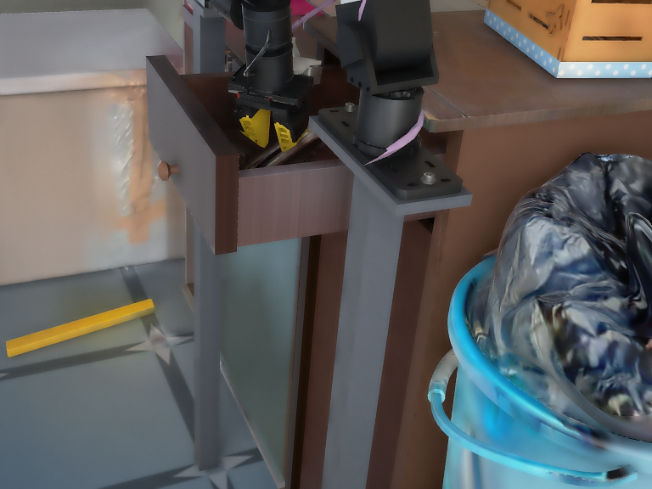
Query: In this image, which is closer: the spot at (92, 387) or the spot at (525, 45)?
Result: the spot at (525, 45)
Query: In this image, which is closer: the yellow bar at (113, 317) or the spot at (64, 465)?
Result: the spot at (64, 465)
Query: In this image, which is closer: the spot at (245, 449) or the spot at (351, 283)?
Result: the spot at (351, 283)
Query: distance camera the spot at (154, 304)
Result: approximately 2.36 m
Query: What's the distance to the spot at (48, 269) from the camera position?
Result: approximately 2.40 m
Query: How long would a straight line from the spot at (64, 465) to the yellow bar at (113, 317) be?
Result: approximately 0.51 m
